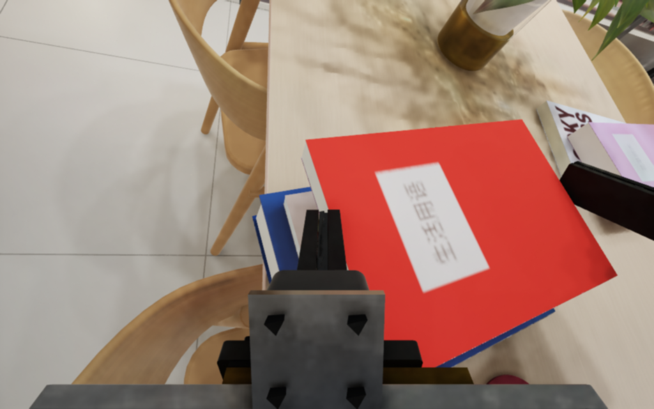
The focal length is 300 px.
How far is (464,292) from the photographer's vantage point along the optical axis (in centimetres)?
17.8

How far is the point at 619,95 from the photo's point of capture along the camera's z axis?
0.749m

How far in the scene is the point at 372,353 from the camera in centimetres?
6.0

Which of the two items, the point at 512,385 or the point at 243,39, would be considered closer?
the point at 512,385

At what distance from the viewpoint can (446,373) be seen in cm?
8.3

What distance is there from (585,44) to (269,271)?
1052mm

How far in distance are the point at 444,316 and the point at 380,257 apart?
4.9 cm

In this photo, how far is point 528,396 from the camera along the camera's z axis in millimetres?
74

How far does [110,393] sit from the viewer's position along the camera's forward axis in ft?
0.243

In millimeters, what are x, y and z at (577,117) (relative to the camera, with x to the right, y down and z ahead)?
(419, -145, 497)

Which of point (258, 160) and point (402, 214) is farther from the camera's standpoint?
point (258, 160)

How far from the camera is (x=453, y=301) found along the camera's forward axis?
0.567ft

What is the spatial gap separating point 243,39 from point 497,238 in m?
0.801

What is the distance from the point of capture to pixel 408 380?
3.19 inches

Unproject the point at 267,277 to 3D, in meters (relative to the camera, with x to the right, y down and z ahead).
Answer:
(-0.053, 0.065, 0.267)

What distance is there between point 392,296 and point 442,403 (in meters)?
0.091

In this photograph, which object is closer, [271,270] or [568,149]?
[271,270]
